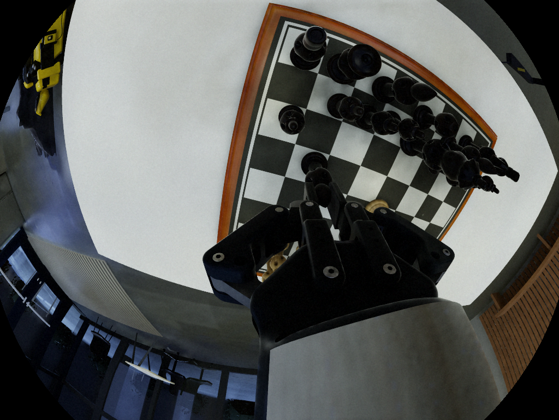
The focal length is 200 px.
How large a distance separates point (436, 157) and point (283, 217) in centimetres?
15.4

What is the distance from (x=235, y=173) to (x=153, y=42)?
200 mm

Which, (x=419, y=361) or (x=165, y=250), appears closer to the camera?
(x=419, y=361)

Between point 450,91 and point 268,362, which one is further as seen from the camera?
point 450,91

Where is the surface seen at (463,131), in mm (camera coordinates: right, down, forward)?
(247, -105, 176)

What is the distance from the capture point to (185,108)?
0.20 metres

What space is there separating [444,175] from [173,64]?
37.2 cm

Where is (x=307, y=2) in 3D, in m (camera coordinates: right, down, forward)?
(0.029, -0.216, 0.129)

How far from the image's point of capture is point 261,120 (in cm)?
19.4

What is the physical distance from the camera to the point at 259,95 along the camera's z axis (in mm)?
180

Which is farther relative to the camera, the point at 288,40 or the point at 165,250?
the point at 165,250

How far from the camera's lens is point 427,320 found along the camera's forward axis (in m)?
0.03

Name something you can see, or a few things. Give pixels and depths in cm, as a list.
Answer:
- black knight (342, 66): 12.6 cm
- black rook (304, 51): 11.2 cm

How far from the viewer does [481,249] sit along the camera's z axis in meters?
0.31

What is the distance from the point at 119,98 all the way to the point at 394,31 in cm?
34.9

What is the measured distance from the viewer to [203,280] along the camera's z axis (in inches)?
14.20

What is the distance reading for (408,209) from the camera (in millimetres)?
244

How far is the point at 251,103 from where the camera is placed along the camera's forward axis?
7.24 inches
